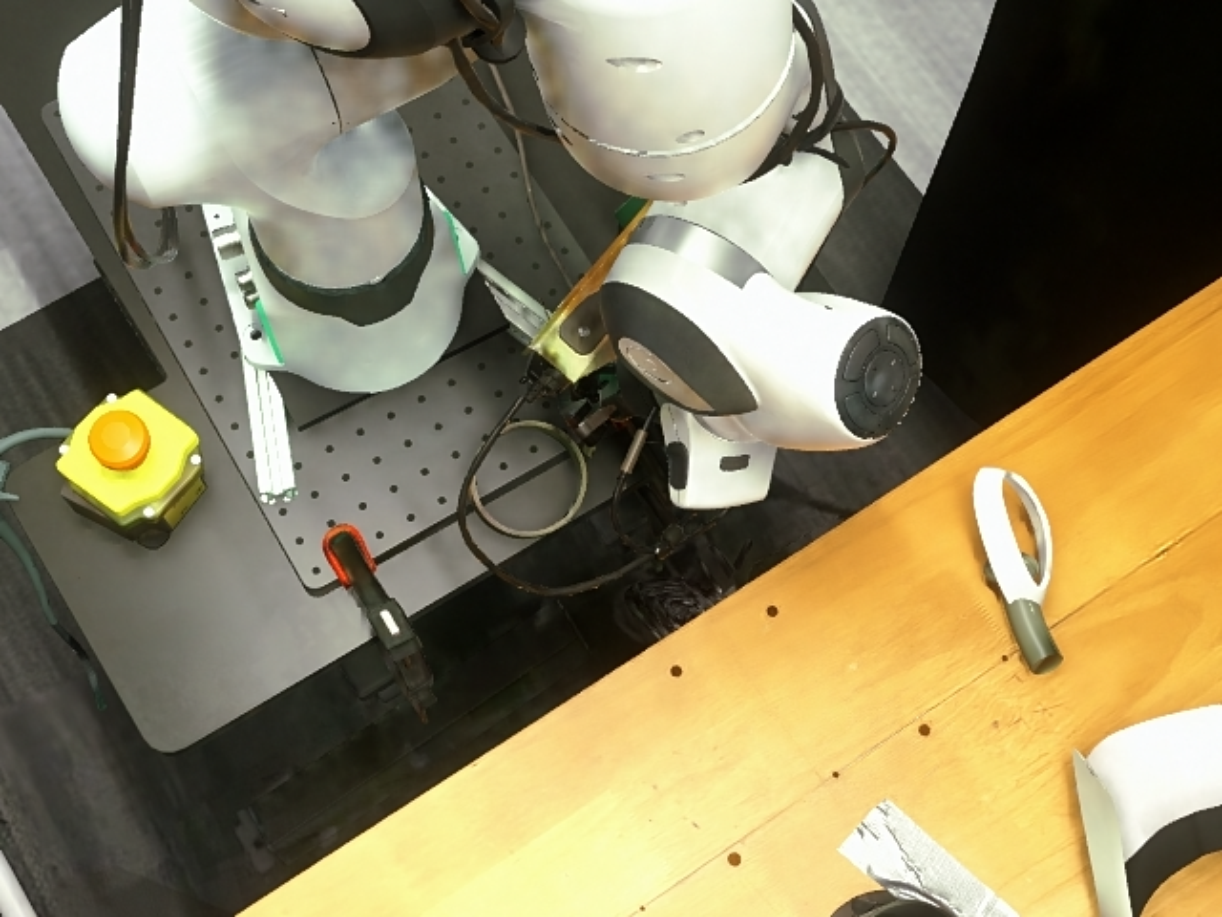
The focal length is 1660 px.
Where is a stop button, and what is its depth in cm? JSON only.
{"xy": [132, 482], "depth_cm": 114.0}
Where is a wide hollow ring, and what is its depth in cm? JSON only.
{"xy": [571, 511], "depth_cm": 117.7}
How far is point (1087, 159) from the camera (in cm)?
159.1
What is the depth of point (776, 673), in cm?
115.0
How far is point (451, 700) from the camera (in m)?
1.91
